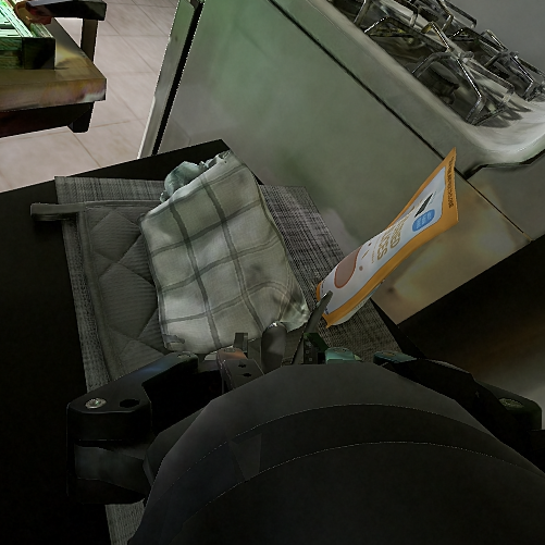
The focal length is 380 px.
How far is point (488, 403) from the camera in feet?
0.283

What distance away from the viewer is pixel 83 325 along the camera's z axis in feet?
0.976

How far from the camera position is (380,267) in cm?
33.8

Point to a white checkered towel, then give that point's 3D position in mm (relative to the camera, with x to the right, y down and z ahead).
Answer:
(210, 248), at (-54, -21, 322)

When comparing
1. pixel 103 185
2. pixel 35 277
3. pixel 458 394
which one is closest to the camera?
pixel 458 394

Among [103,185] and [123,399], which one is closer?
[123,399]

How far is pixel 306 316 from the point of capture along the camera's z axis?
0.353m

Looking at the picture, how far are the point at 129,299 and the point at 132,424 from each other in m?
0.233

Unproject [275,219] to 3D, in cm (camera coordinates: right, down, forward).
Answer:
(0.3, -6.9, 48.1)

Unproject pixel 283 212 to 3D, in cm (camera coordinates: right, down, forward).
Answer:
(1.4, -8.0, 49.6)

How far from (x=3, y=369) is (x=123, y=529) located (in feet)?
0.447

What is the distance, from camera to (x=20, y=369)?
0.862 ft

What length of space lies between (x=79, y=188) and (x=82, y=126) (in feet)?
1.082

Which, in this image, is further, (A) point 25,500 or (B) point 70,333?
(B) point 70,333

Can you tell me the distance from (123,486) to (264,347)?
0.103 metres

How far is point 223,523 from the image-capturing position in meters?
0.038

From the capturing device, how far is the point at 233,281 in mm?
314

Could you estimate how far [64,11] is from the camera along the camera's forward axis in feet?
1.471
